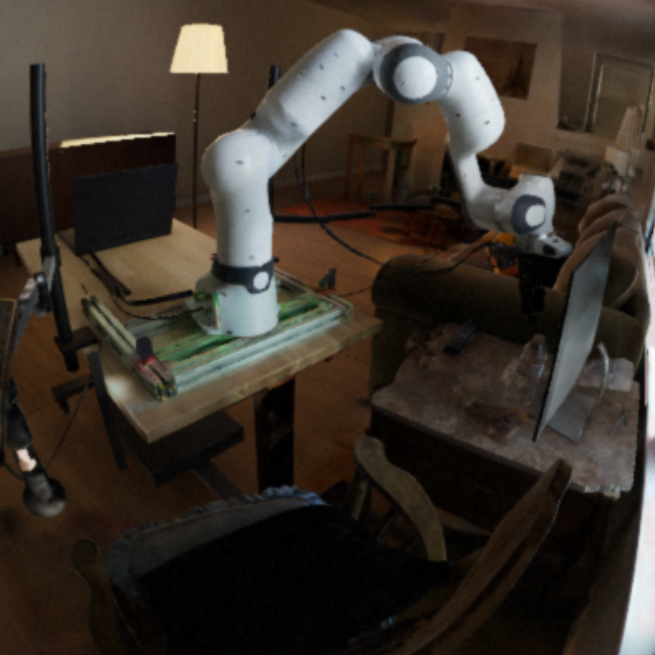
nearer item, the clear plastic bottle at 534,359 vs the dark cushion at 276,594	The dark cushion
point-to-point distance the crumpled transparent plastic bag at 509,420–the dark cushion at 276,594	67.2 cm
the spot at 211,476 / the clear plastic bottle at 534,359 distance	102.6 cm
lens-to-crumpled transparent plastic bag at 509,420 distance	98.9 cm
